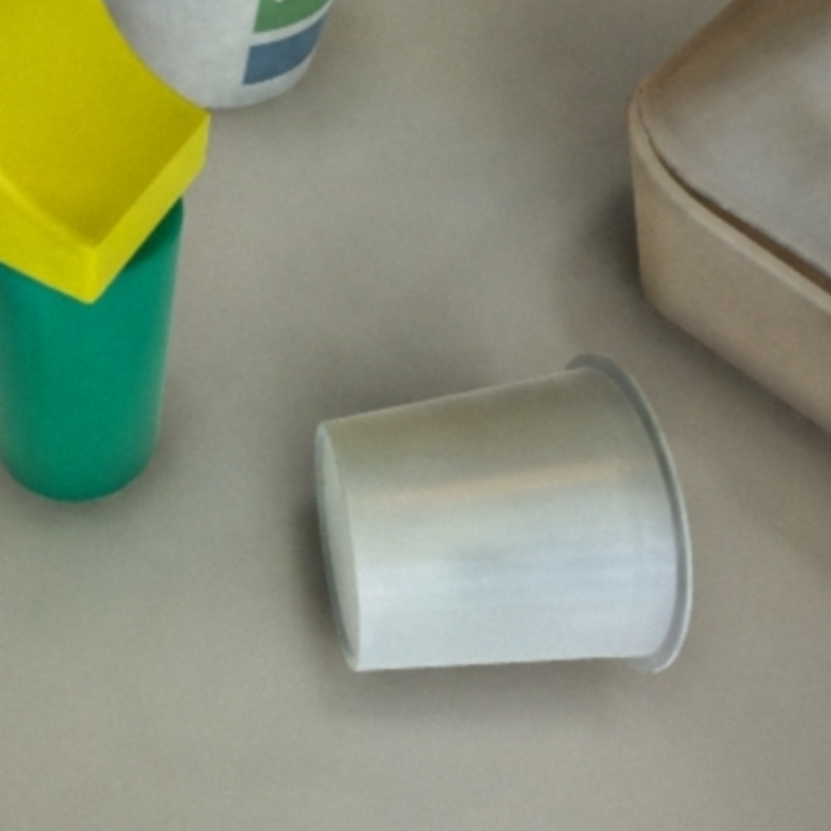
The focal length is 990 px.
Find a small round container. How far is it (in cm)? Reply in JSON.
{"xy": [537, 562], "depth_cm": 13.4}
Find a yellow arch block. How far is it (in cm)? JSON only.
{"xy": [65, 197], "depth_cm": 11.4}
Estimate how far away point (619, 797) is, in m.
0.15
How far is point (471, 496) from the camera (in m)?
0.14
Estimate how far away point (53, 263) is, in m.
0.12
